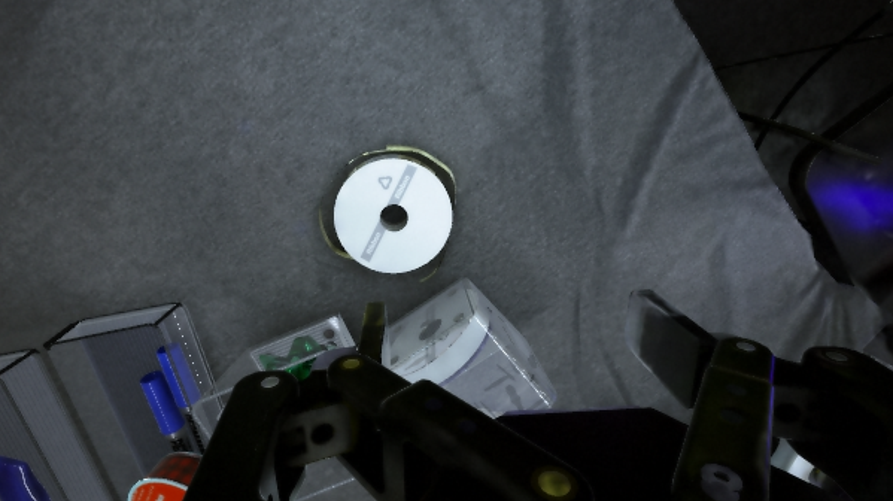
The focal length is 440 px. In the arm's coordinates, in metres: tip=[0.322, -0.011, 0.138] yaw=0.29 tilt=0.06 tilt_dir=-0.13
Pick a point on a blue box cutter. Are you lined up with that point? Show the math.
Blue box cutter: pixel (20, 486)
Going straight down, the gripper lands at: (448, 212)
Error right in the picture: about -0.303 m
Error up in the picture: about -0.174 m
Picture right, in the arm's axes = (cos(yaw), sin(yaw)) = (cos(0.29), sin(0.29)) = (0.958, 0.286)
Picture up, in the arm's axes = (-sin(yaw), cos(yaw)) = (-0.286, 0.958)
Move = error right * picture right + error up * picture up = -0.303 * (0.958, 0.286) + (-0.174) * (-0.286, 0.958) = (-0.241, -0.253) m
New position = tip + move = (0.322, -0.011) + (-0.241, -0.253) = (0.081, -0.264) m
Length of the move = sqrt((-0.241)^2 + (-0.253)^2) = 0.349 m
Lined up (within 0.02 m)? 0.349 >= 0.02, so no
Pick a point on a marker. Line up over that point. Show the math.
Marker: pixel (164, 418)
Going straight down, the gripper lands at: (448, 212)
Error right in the picture: about -0.217 m
Error up in the picture: about -0.149 m
Picture right, in the arm's axes = (cos(yaw), sin(yaw)) = (cos(0.29), sin(0.29)) = (0.958, 0.286)
Picture up, in the arm's axes = (-sin(yaw), cos(yaw)) = (-0.286, 0.958)
Move = error right * picture right + error up * picture up = -0.217 * (0.958, 0.286) + (-0.149) * (-0.286, 0.958) = (-0.165, -0.205) m
New position = tip + move = (0.322, -0.011) + (-0.165, -0.205) = (0.157, -0.216) m
Length of the move = sqrt((-0.165)^2 + (-0.205)^2) = 0.263 m
Already lined up (within 0.02 m)? 0.263 >= 0.02, so no
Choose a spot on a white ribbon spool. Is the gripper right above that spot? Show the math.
White ribbon spool: pixel (357, 203)
Going straight down, the gripper lands at: (448, 212)
Error right in the picture: about -0.063 m
Error up in the picture: about 0.008 m
Picture right, in the arm's axes = (cos(yaw), sin(yaw)) = (cos(0.29), sin(0.29)) = (0.958, 0.286)
Picture up, in the arm's axes = (-sin(yaw), cos(yaw)) = (-0.286, 0.958)
Move = error right * picture right + error up * picture up = -0.063 * (0.958, 0.286) + 0.008 * (-0.286, 0.958) = (-0.063, -0.010) m
New position = tip + move = (0.322, -0.011) + (-0.063, -0.010) = (0.259, -0.021) m
Length of the move = sqrt((-0.063)^2 + (-0.010)^2) = 0.064 m
Lined up (within 0.02 m)? 0.064 >= 0.02, so no
